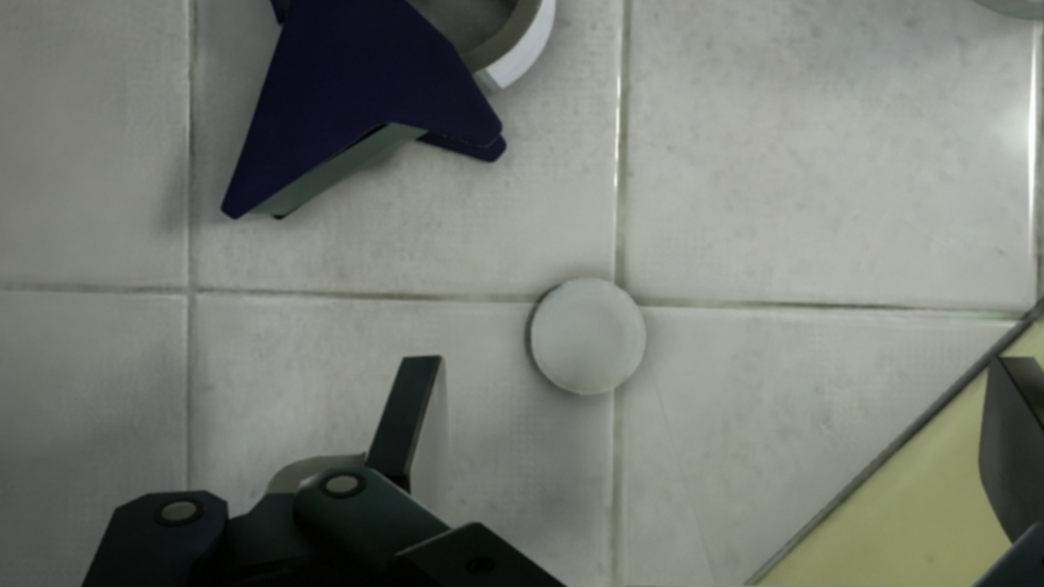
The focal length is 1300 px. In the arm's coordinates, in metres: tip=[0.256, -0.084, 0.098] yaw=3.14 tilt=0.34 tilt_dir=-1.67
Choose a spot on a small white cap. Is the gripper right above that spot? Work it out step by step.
Small white cap: at (566, 331)
Spot straight below the gripper: (662, 320)
Error right in the picture: about -0.025 m
Error up in the picture: about -0.003 m
Picture right, in the arm's axes = (cos(yaw), sin(yaw)) = (cos(3.14), sin(3.14)) = (-1.000, 0.002)
Picture up, in the arm's axes = (-sin(yaw), cos(yaw)) = (-0.002, -1.000)
Move = error right * picture right + error up * picture up = -0.025 * (-1.000, 0.002) + (-0.003) * (-0.002, -1.000) = (0.025, 0.003) m
New position = tip + move = (0.256, -0.084) + (0.025, 0.003) = (0.281, -0.081) m
Length of the move = sqrt(0.025^2 + 0.003^2) = 0.025 m
Lined up (within 0.02 m)? 0.025 >= 0.02, so no
